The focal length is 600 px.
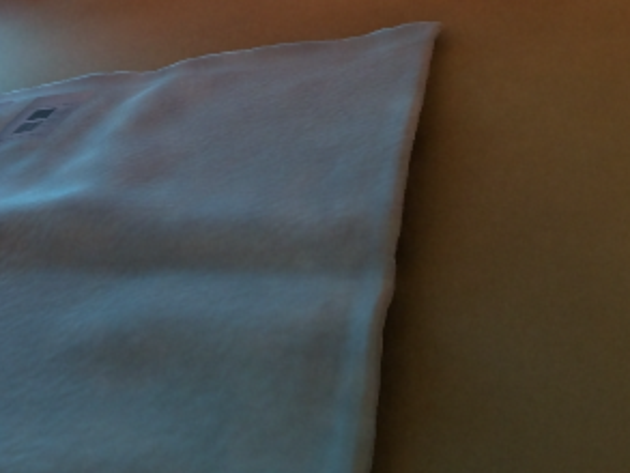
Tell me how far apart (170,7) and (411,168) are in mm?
288

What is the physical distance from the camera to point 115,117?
25.9 cm

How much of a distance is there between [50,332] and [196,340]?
0.153ft

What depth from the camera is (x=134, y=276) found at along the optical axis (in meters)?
0.164

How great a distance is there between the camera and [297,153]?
0.193m

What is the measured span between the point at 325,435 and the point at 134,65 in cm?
27.1

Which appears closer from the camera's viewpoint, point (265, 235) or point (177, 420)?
point (177, 420)

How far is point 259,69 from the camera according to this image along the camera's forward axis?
0.267 metres

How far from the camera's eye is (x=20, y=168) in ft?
0.790

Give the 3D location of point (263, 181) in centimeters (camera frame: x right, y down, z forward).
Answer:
(-1.6, -1.6, 18.3)

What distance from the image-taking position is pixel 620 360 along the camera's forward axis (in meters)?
0.116

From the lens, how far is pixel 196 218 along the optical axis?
16.9cm

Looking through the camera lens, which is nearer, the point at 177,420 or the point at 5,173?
the point at 177,420

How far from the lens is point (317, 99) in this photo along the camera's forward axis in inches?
8.85

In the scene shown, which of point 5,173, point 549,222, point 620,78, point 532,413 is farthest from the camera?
point 5,173

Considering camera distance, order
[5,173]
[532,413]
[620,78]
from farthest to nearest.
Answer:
[5,173]
[620,78]
[532,413]

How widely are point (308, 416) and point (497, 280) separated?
5.5cm

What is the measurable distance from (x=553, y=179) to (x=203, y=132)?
0.400 feet

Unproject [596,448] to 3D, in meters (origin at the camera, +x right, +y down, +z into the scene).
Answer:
(0.046, 0.035, 0.103)

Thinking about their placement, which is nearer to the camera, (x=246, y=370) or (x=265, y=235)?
(x=246, y=370)

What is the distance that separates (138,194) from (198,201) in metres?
0.024

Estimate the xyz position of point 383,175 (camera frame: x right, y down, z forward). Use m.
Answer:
(0.018, -0.017, 0.168)

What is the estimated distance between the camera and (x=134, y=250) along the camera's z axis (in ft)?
0.554
